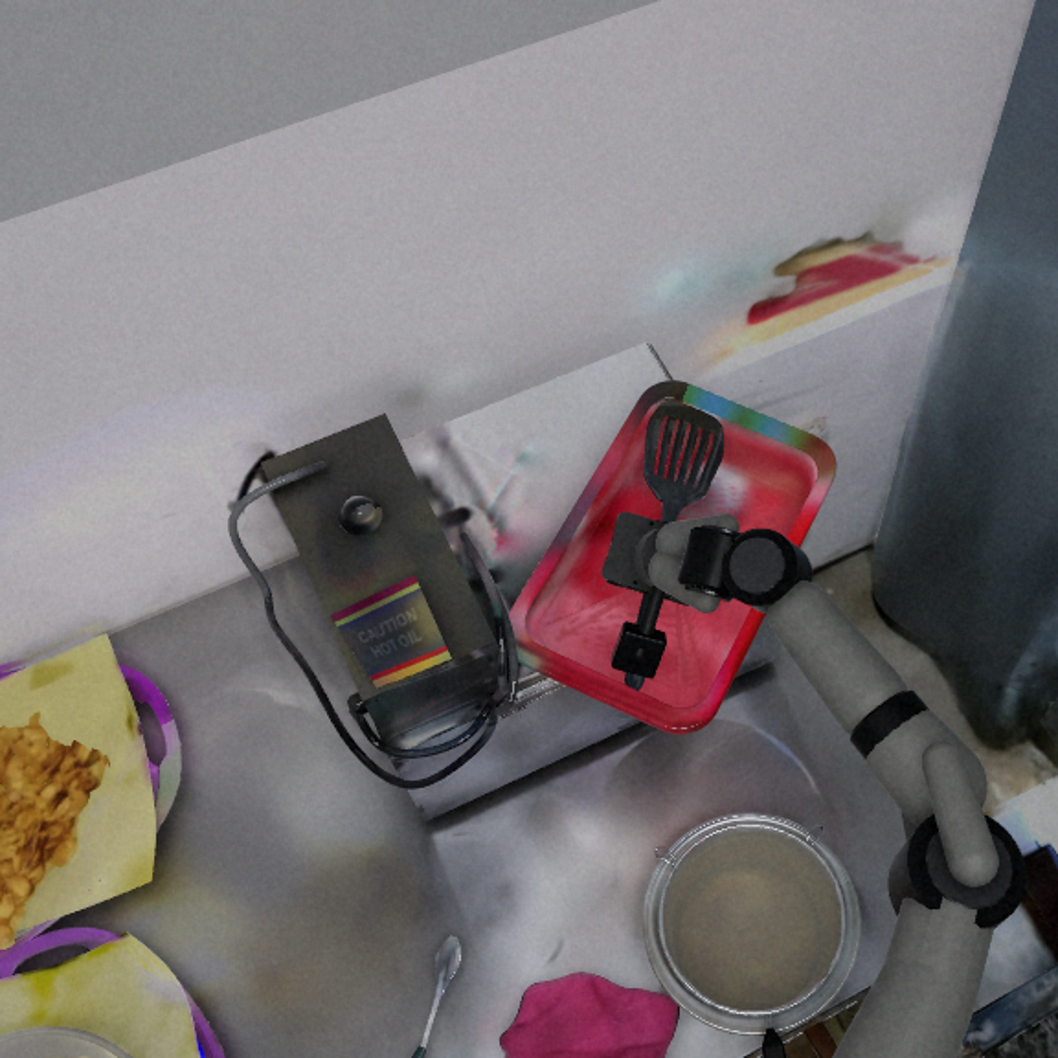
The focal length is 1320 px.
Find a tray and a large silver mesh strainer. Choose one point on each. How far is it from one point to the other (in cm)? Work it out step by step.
Tray: at (171, 776), depth ~ 152.5 cm
Large silver mesh strainer: at (737, 935), depth ~ 144.4 cm
Difference in the image plane ~ 66.9 cm
Depth difference = 152.5 - 144.4 = 8.1 cm
Straight-line distance = sqrt(difference in the image plane**2 + depth difference**2) = sqrt(66.9**2 + 8.1**2) = 67.4 cm
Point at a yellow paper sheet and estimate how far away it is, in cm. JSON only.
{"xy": [96, 709], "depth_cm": 156.0}
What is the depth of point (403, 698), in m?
1.264
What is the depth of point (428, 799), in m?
1.468
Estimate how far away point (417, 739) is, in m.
1.330
